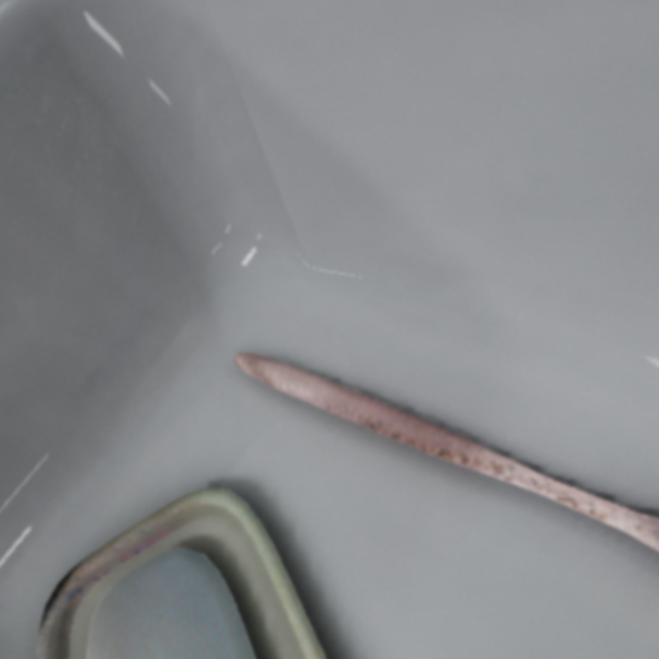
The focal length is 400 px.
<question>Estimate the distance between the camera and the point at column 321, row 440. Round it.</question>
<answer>About 6 inches</answer>
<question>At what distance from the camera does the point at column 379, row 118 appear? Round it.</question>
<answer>About 6 inches</answer>
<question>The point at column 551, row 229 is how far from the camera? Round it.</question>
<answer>About 5 inches</answer>
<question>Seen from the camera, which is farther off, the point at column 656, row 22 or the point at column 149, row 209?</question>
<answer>The point at column 149, row 209</answer>
